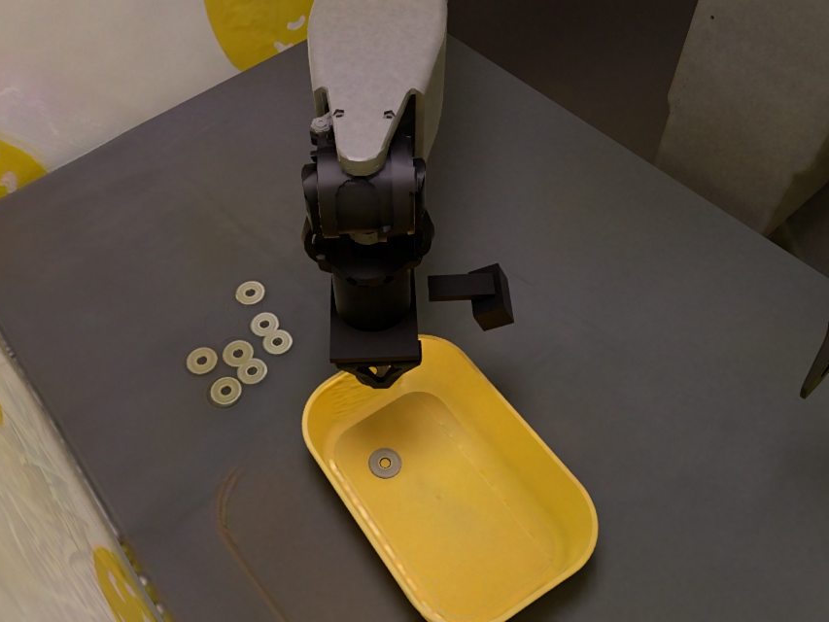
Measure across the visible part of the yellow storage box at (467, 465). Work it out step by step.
True size ≈ 16.9 cm
Edges: (365, 534), (528, 424)
Size in the image = √((528 − 365)² + (534 − 424)²) = 197 px
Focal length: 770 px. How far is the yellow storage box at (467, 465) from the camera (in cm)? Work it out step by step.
Distance = focal length × true size ÷ size in the image = 770 × 16.9 ÷ 197 = 66.1 cm
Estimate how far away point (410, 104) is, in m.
0.518
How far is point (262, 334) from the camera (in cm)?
80.5
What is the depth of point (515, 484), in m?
0.682
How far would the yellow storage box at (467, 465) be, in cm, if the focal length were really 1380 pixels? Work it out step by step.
Distance = focal length × true size ÷ size in the image = 1380 × 16.9 ÷ 197 = 118.4 cm
